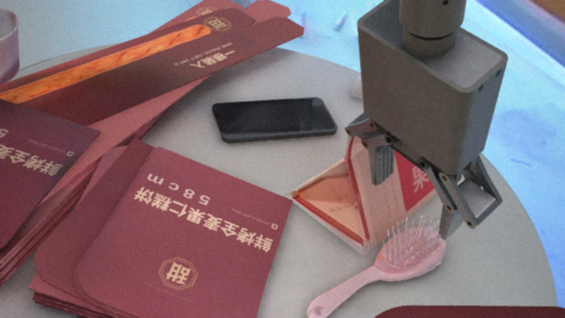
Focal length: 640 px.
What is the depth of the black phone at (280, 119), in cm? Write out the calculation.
True size ≈ 14.8 cm
Edge pixels: (215, 123), (331, 116)
Size in the image = √((331 - 215)² + (123 - 116)²) = 116 px
Distance = focal length · true size / size in the image = 640 · 14.8 / 116 = 81.7 cm
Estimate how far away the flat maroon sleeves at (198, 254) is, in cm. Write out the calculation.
True size ≈ 15.6 cm
Edge pixels: (109, 218), (266, 281)
Size in the image = √((266 - 109)² + (281 - 218)²) = 169 px
Distance = focal length · true size / size in the image = 640 · 15.6 / 169 = 59.1 cm
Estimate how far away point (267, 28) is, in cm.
89.4
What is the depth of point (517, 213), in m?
0.73
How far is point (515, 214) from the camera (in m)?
0.73
